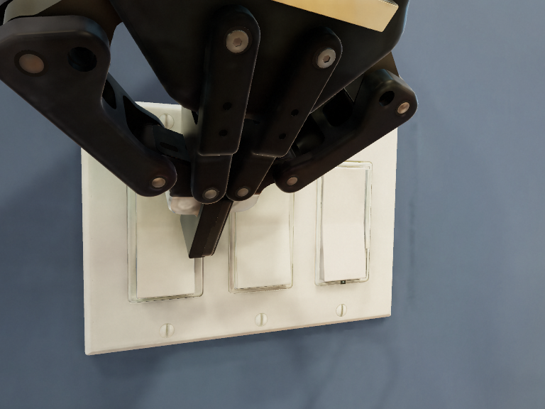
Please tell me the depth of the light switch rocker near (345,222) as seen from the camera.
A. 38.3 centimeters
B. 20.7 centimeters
B
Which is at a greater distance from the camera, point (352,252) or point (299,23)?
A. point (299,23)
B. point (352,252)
B
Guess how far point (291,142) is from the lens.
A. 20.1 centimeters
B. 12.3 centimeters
B
